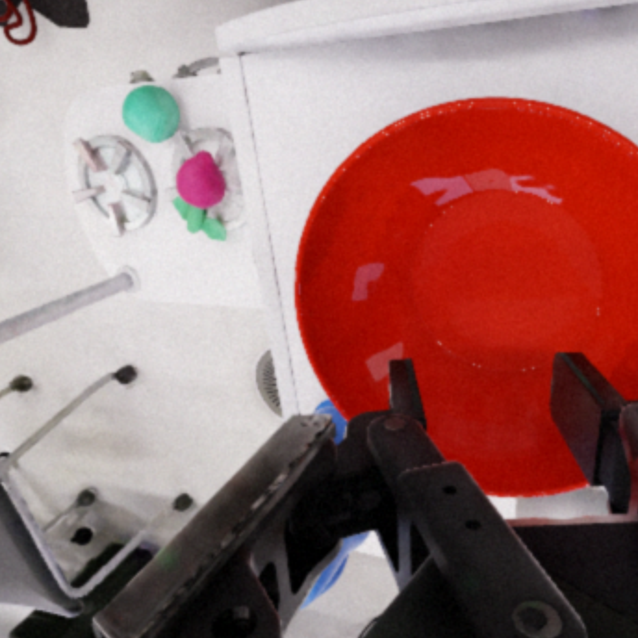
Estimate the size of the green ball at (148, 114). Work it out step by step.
Actual span ≈ 6.6 cm
Edges: (122, 114), (179, 114)
Apparent span = 179 − 122 = 57 px
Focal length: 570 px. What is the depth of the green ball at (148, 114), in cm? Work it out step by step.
Distance = focal length × actual span ÷ apparent span = 570 × 6.6 ÷ 57 = 66.0 cm
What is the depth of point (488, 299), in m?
0.263
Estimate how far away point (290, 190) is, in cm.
28.2
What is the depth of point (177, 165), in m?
0.744
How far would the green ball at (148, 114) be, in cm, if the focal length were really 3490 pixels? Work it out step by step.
Distance = focal length × actual span ÷ apparent span = 3490 × 6.6 ÷ 57 = 404.1 cm
